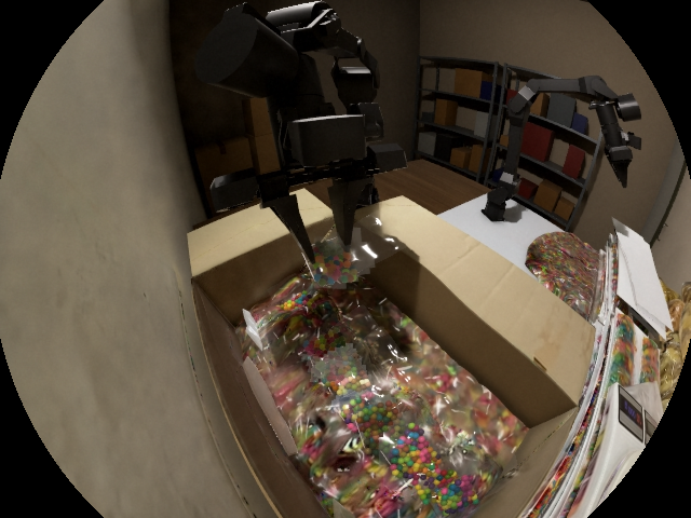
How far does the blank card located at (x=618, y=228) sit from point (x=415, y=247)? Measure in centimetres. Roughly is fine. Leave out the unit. 73
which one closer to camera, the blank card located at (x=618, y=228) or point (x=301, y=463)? point (x=301, y=463)
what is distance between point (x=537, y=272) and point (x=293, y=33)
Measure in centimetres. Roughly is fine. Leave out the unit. 67
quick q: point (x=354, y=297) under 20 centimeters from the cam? no
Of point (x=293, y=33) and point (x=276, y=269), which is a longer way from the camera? point (x=276, y=269)
